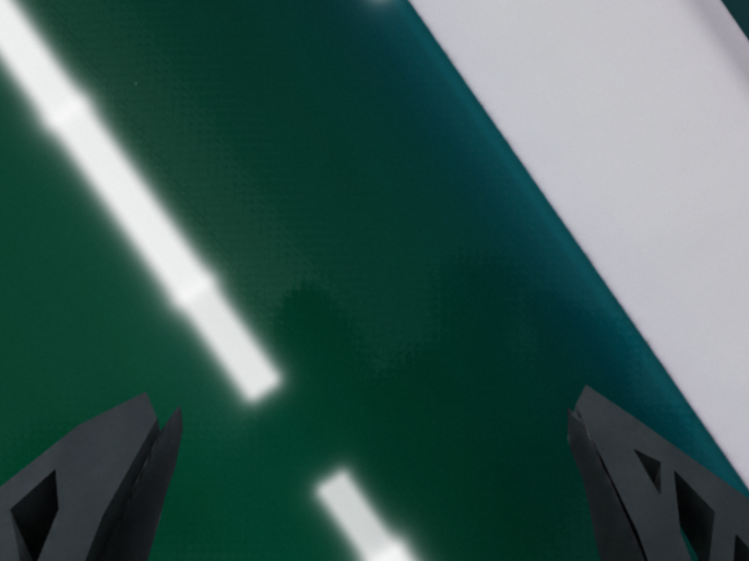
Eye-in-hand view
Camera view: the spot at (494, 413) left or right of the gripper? Right.
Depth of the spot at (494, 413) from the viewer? ~6.8 inches.
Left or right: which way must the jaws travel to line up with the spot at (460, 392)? Right.
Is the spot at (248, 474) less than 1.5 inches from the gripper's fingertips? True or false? False.
